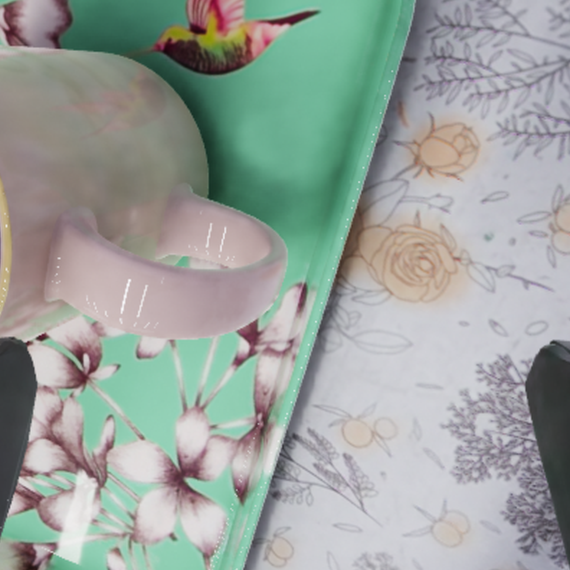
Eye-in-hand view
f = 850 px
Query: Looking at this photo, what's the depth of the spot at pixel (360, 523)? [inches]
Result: I'd estimate 12.5 inches.
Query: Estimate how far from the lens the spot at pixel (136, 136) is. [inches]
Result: The camera is 9.8 inches from the spot at pixel (136, 136).
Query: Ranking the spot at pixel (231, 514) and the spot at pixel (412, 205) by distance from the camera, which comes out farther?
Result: The spot at pixel (231, 514) lies farther out.
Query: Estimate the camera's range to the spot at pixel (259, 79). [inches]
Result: I'd say 11.3 inches.
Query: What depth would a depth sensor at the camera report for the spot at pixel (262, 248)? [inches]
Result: Its depth is about 10.3 inches.
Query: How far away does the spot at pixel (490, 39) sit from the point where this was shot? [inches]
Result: Looks like 10.4 inches.
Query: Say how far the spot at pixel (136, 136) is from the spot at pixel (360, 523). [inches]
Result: I get 6.5 inches.
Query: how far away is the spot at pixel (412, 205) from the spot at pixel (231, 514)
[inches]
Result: About 5.5 inches apart.
